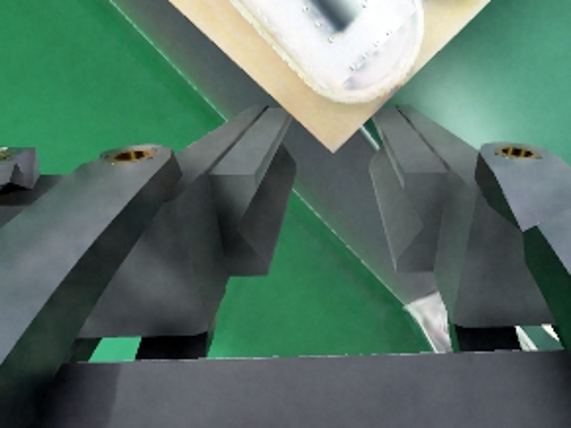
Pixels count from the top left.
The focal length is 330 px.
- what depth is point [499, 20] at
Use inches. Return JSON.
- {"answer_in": 4.0}
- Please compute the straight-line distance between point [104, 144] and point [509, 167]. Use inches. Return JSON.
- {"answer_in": 6.5}
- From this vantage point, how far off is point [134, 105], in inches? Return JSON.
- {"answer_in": 6.0}
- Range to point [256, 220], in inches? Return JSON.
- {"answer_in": 2.7}
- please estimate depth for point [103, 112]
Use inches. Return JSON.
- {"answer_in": 6.1}
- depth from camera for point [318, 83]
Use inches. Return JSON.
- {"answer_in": 3.5}
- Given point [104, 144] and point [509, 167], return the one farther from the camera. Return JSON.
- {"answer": "point [104, 144]"}
